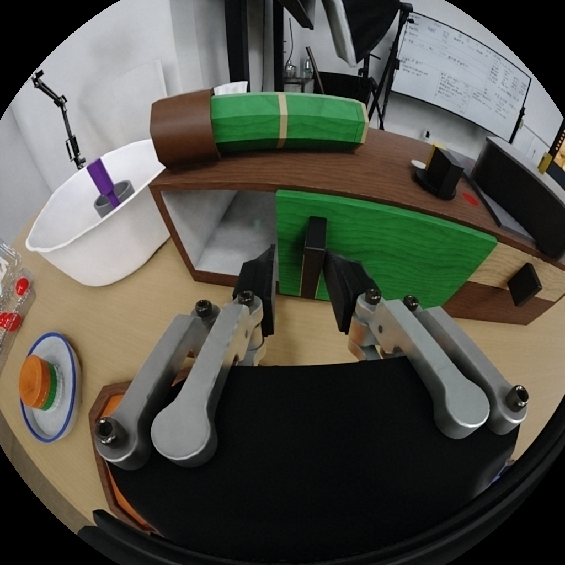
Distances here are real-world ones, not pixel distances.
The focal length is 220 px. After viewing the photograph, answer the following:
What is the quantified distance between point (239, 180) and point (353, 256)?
0.267 feet

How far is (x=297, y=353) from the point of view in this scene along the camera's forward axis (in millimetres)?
172

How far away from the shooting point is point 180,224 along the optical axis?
0.518 feet

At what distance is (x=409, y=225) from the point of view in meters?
0.11

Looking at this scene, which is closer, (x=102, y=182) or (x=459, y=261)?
(x=459, y=261)

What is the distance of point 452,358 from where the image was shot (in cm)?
4.2

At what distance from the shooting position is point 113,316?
18.8 cm

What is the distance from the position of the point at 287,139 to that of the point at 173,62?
1.553 ft

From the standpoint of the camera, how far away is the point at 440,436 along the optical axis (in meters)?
0.03

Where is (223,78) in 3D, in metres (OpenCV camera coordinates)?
(-0.181, -0.628, 0.473)

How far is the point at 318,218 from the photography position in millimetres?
114

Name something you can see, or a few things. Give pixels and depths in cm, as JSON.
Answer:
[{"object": "layered food cylinder", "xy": [52, 382], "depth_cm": 12.0}, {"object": "pan", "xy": [518, 195], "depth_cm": 8.9}, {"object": "green octagonal cylinder", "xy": [311, 126], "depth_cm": 11.2}, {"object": "lid", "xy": [494, 143], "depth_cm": 9.1}, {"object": "plate", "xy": [52, 348], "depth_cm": 15.6}, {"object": "cap", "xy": [192, 144], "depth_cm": 10.4}]

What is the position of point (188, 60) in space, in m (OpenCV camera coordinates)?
(-0.213, -0.503, 0.297)

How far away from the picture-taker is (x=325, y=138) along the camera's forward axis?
120mm

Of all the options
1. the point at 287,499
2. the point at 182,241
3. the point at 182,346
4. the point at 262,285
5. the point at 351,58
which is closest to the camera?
the point at 287,499

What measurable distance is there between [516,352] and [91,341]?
0.48 metres

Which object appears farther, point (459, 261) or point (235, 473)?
point (459, 261)

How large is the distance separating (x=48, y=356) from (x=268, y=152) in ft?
1.05
